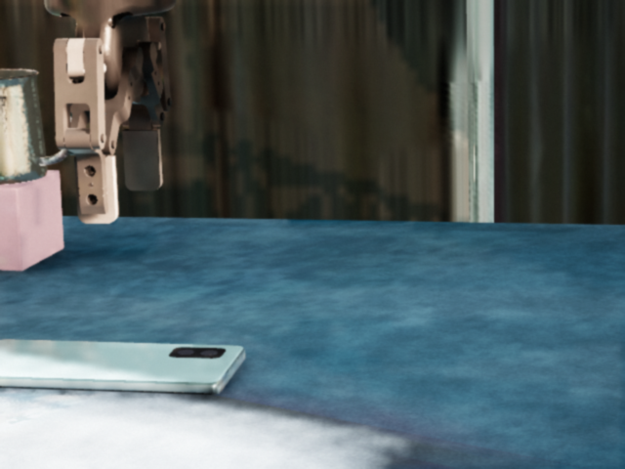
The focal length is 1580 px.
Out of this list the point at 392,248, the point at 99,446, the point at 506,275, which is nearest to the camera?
the point at 99,446

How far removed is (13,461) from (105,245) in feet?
1.594

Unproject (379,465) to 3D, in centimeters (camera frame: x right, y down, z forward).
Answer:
(3.4, 11.7, 79.7)

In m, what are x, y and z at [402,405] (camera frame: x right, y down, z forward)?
(0.051, 0.096, 0.886)

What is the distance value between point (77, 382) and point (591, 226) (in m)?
0.545

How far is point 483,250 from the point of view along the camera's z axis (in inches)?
48.70

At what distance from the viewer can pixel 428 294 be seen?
1114mm

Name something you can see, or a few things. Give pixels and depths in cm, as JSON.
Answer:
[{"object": "thin rectangular slab", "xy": [168, 368], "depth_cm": 93.2}]

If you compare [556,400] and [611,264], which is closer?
[556,400]

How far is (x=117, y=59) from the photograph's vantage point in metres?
0.881

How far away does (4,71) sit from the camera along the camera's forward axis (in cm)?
124.9

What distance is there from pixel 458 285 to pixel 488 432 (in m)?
0.304

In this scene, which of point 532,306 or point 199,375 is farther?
point 532,306

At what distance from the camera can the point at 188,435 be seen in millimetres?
848

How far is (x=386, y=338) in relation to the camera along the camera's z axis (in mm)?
1013

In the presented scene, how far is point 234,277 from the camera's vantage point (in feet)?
3.856

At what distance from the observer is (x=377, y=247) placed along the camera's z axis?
1.257 meters

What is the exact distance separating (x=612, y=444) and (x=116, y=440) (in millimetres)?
262
